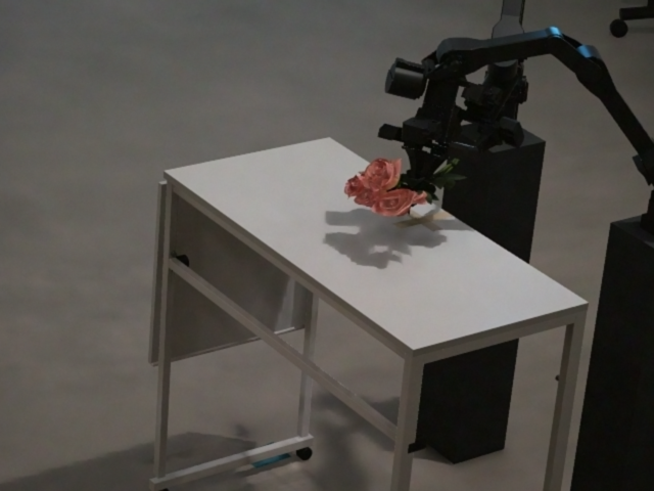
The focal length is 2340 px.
Distance of pixel (441, 122) from camera < 2.7m? (yes/no) Answer: no
For the log: distance between pixel (63, 386) and the pink rose bouquet at (380, 189) in m? Answer: around 1.27m
Please report the distance between the lens and the pink rose bouquet at (380, 189). Give it in m. Answer: around 4.23m
depth from camera for pixel (378, 246)
Give it in m. Answer: around 4.30m
Looking at this photo, what's the depth of pixel (188, 282) in m? Answer: around 4.54m
